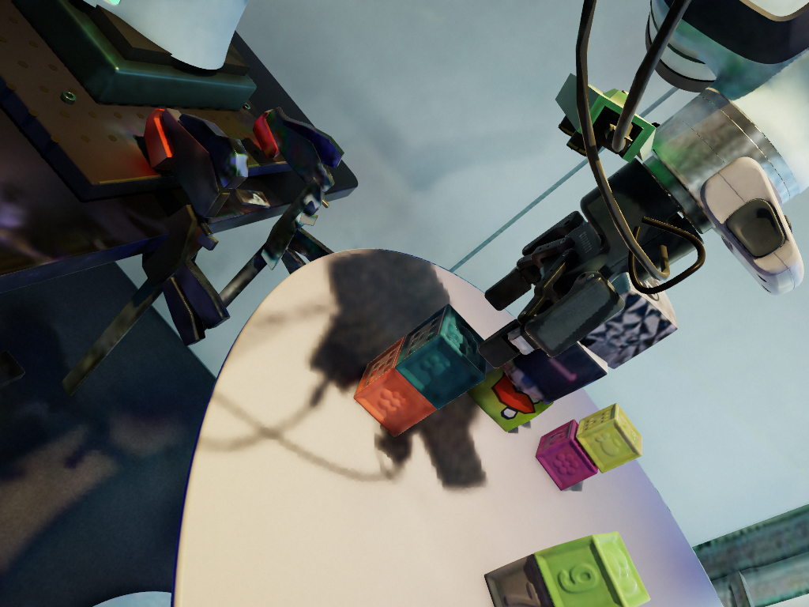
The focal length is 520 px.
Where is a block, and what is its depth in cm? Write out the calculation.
Pixel: (600, 434)
Opposite edges: (592, 414), (627, 462)
Size in the image = sqrt((627 - 592)^2 + (462 - 414)^2) = 59 px
Real size: about 7.4 cm
Distance from the camera = focal length * real size / size in the image = 520 * 7.4 / 59 = 65.2 cm
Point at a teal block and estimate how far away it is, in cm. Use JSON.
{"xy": [430, 359], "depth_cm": 41.9}
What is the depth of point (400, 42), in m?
1.206
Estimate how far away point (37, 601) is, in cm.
106.9
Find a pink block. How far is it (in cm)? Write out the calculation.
Pixel: (562, 468)
Opposite edges: (551, 430), (577, 482)
Size in the image = sqrt((577 - 551)^2 + (482 - 430)^2) = 58 px
Real size: about 7.4 cm
Distance from the camera = focal length * real size / size in the image = 520 * 7.4 / 58 = 66.3 cm
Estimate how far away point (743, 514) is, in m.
1.311
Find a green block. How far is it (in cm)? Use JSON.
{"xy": [592, 565], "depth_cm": 39.1}
